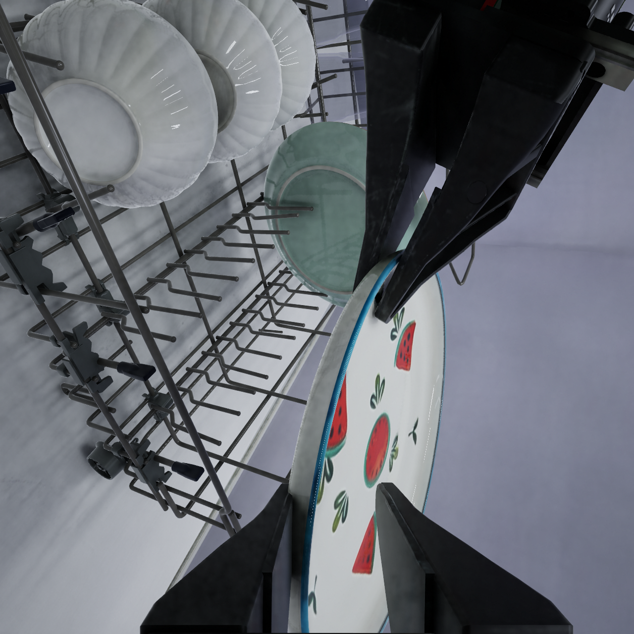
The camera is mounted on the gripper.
Where do I need to move, side to side and up and down, to be pointing at the grey wire dish rack @ (57, 206)? Use meters. left by 0.173 meters, then up by 0.146 meters
Determine whether the spot at pixel (111, 342) is within 0.5 meters of the end-effector fingertips. yes
Horizontal and vertical move so the jaws point at the spot at pixel (145, 383)? Use meters. left by 0.156 meters, then up by 0.019 meters
Is the fingertip distance to the spot at pixel (143, 387) shorter than 0.21 meters? no
How far forward is the grey wire dish rack @ (57, 206), measured from the fingertips along where the gripper points? Use meters. 0.124 meters
